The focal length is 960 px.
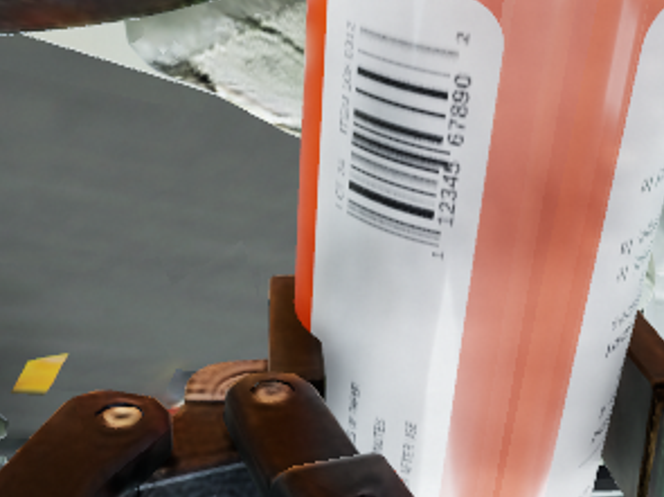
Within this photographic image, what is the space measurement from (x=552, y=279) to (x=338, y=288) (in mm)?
28

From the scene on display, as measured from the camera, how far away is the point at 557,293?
0.397ft

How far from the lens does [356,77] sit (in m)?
0.11

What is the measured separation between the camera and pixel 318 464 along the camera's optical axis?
0.10 meters

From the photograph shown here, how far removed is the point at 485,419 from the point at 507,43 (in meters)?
0.05

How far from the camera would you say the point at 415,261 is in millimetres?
120

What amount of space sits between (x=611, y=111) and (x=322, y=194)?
0.04 m

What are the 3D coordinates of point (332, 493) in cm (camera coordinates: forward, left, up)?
(9.4, 0.0, -2.3)

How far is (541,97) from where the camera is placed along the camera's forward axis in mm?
106

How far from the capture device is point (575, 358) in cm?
12.9

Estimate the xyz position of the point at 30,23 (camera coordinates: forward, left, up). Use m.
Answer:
(0.539, 0.174, 0.130)

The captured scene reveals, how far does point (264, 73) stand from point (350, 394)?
61.1cm

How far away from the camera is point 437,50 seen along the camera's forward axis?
105mm

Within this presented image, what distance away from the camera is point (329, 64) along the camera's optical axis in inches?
4.62

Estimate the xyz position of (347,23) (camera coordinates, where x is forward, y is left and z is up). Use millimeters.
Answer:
(112, -2, 27)

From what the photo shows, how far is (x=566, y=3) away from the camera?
0.10m
